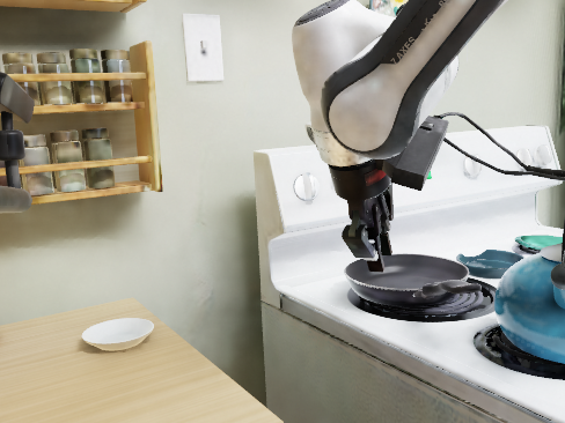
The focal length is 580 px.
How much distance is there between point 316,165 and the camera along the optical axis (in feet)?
3.33

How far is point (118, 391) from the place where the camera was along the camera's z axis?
67.8 centimetres

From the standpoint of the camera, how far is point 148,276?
1040mm

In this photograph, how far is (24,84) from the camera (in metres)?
0.83

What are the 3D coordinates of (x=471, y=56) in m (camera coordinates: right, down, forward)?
(0.457, -0.376, 1.388)

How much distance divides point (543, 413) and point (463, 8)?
396 millimetres

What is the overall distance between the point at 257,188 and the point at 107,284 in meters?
0.31

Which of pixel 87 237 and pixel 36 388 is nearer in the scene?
pixel 36 388

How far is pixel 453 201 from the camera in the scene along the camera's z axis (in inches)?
45.62

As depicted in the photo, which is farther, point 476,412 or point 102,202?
point 102,202

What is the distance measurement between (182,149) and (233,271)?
0.841 ft

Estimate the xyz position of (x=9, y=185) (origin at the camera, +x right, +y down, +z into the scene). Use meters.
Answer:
(-0.307, -0.029, 0.661)

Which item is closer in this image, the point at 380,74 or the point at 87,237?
the point at 380,74

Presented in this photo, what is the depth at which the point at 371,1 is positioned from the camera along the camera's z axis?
116.4 centimetres

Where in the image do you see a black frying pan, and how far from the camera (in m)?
[397,287], 0.959 m

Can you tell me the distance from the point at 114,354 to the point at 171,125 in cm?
42.4

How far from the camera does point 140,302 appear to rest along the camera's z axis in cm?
103.8

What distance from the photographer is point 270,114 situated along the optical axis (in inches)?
44.32

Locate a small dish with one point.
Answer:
[115, 331]
